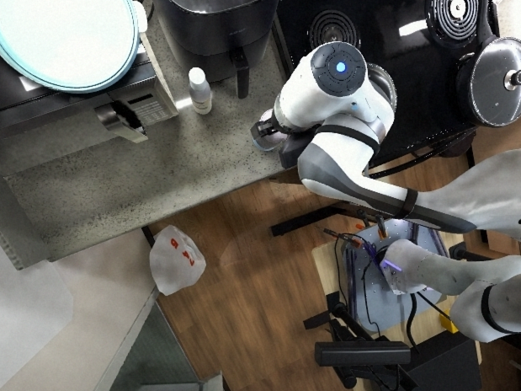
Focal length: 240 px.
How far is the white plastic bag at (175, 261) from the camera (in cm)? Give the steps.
Physical span ≈ 35.5 cm
Edge pixels: (161, 230), (187, 286)
Apparent span = √((187 − 161)² + (286 − 230)²) = 62 px
Depth = focal length × physical span ÷ apparent span = 240 × 35.5 ÷ 62 = 137.4 cm
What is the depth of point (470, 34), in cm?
80.1
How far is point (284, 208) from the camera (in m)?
1.711
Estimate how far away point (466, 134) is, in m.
0.932
